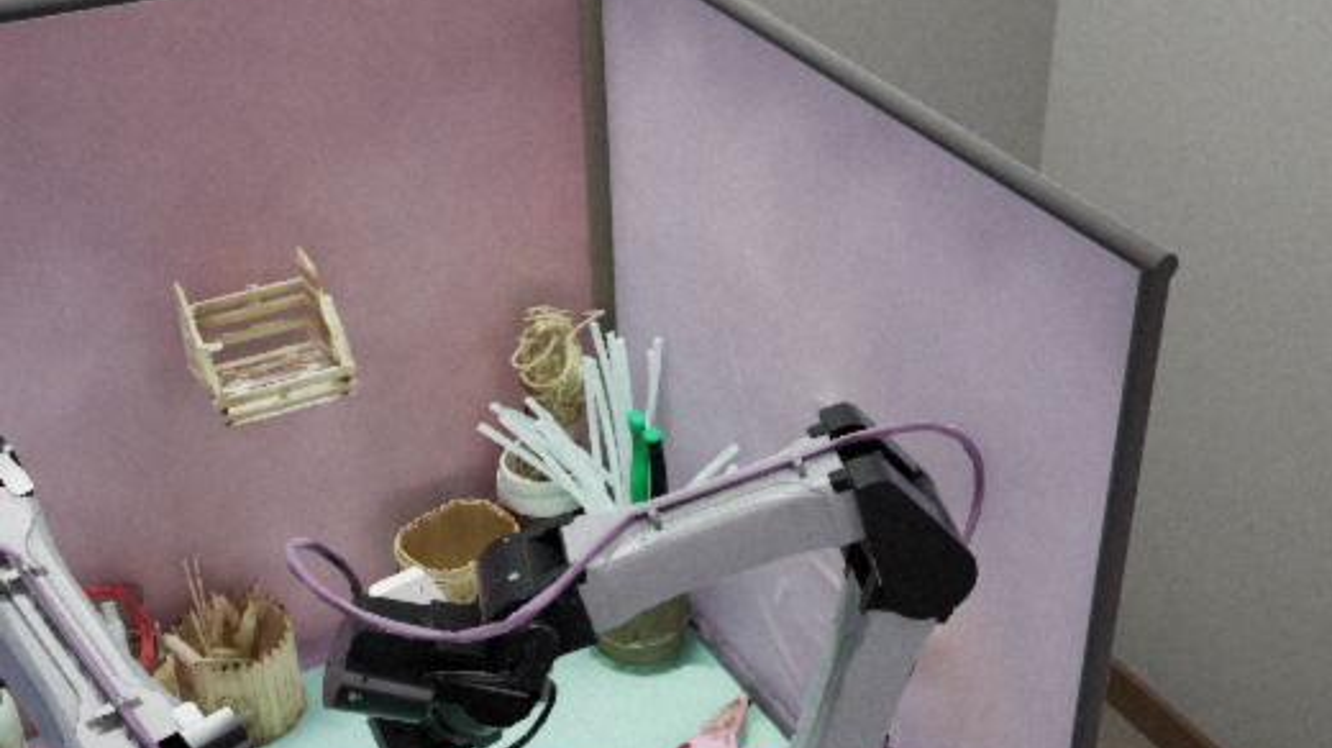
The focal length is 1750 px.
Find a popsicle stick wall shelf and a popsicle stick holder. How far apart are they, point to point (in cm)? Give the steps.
Popsicle stick wall shelf: at (339, 365), depth ~ 144.8 cm
Popsicle stick holder: at (254, 669), depth ~ 149.9 cm
Gap across the image ~ 27.4 cm
Depth gap = 149.9 - 144.8 = 5.1 cm
Total distance = sqrt(gap across the image**2 + depth gap**2) = sqrt(27.4**2 + 5.1**2) = 27.9 cm
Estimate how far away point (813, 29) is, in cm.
217.0
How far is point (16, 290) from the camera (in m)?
1.35
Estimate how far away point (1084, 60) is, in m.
2.37
